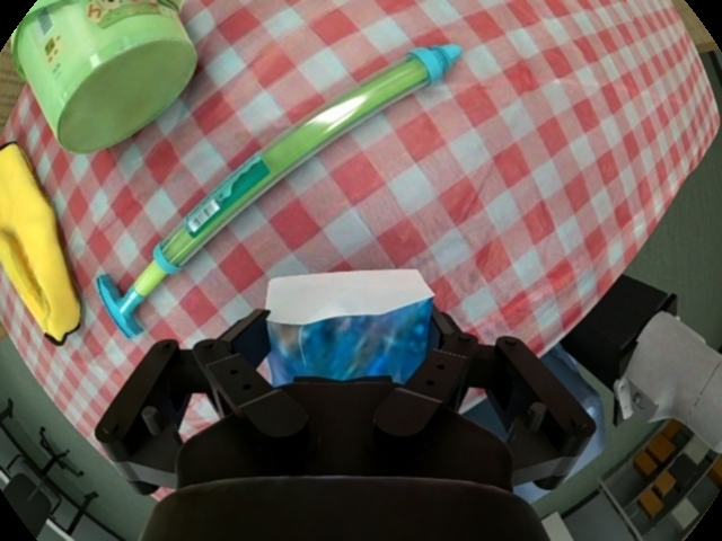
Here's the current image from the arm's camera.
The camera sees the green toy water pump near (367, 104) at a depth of 0.18 metres.
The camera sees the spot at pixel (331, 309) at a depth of 0.13 metres.
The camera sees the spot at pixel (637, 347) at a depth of 0.28 metres.
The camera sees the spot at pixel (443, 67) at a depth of 0.18 metres.
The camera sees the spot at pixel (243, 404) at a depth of 0.06 metres.
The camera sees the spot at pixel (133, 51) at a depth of 0.10 metres.
